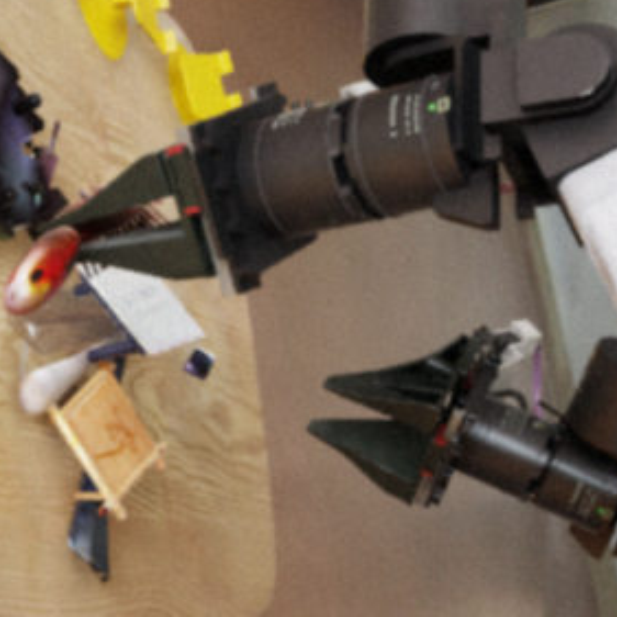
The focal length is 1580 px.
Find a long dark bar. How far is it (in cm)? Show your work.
Pixel: (82, 523)
Edge pixels: (88, 501), (88, 568)
Size in the image = 568 - 501 = 67 px
Real size ≈ 4.4 cm
Depth = focal length * real size / size in the image = 1580 * 4.4 / 67 = 103.8 cm
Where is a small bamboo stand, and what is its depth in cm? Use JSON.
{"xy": [106, 407], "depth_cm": 101.0}
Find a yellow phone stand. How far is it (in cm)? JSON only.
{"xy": [104, 18], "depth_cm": 122.8}
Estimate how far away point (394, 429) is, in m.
1.111
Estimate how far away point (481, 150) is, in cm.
67.7
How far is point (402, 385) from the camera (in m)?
1.067
